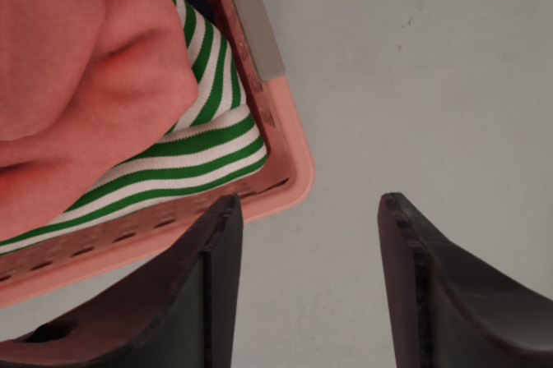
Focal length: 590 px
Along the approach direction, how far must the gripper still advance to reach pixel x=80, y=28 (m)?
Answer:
0.064
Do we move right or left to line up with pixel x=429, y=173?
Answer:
right
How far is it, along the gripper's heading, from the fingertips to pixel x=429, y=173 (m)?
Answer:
0.120
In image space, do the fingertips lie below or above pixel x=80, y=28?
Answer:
below
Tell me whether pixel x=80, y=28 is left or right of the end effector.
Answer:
left
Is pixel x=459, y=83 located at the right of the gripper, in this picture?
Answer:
yes
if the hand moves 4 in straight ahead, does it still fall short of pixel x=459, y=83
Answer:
yes
